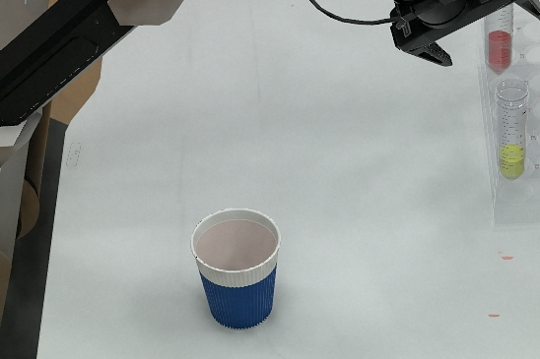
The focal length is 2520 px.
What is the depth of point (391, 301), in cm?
220.6
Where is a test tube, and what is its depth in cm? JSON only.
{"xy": [509, 109], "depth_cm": 222.3}
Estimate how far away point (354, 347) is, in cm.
216.8
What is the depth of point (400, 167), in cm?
233.0
